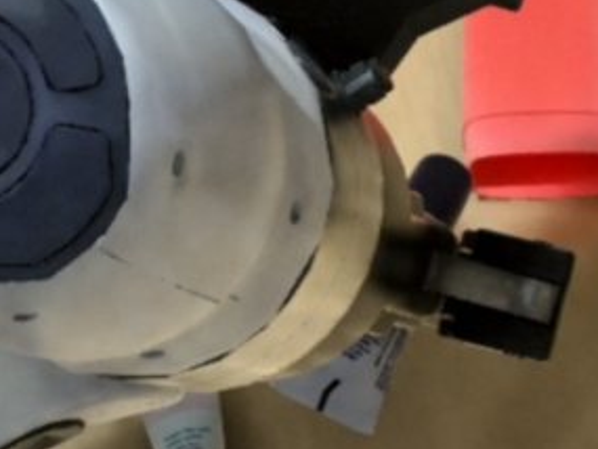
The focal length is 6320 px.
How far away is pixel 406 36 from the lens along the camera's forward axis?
141.1 cm

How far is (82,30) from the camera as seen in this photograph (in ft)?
4.084

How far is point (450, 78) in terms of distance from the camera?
1691 mm

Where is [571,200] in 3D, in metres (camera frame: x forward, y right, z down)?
(1.659, 0.072, -0.006)

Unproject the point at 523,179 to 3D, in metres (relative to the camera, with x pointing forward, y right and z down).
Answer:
(1.661, 0.059, -0.012)

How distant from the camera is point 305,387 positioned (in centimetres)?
156.5

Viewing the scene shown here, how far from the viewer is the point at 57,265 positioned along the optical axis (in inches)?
49.33

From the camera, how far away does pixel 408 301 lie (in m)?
1.466

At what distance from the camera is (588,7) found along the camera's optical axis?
168.0cm

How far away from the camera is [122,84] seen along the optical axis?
1.246 metres

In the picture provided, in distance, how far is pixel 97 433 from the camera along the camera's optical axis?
1.610m

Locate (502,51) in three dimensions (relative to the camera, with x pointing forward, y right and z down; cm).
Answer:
(166.9, 5.4, -4.6)
